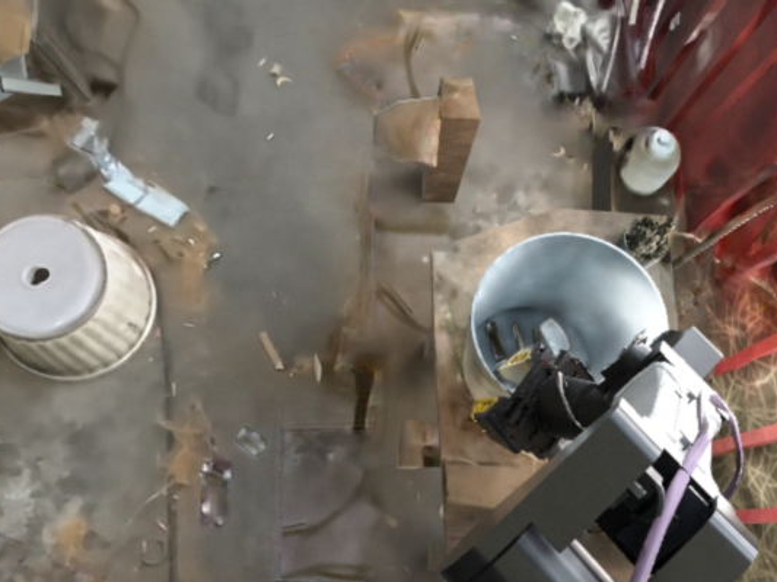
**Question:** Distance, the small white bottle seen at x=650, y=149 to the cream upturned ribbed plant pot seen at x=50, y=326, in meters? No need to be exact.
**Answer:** Around 1.1 m

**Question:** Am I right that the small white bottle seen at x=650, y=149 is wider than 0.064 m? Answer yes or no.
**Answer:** Yes

